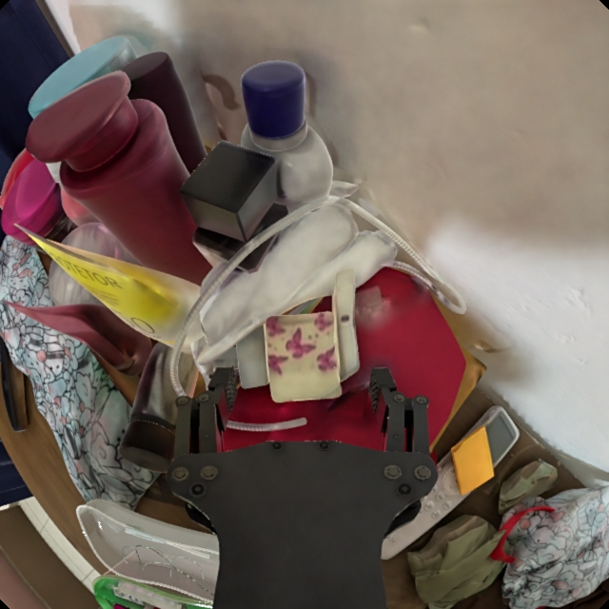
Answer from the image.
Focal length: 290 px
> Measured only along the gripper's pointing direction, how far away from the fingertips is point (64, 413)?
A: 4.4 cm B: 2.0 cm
B
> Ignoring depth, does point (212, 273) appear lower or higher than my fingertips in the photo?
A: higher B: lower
A
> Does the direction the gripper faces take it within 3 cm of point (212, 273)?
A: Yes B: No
B
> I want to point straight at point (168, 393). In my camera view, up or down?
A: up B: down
B
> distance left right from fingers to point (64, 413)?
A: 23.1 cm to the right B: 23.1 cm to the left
B
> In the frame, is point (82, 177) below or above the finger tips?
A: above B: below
A
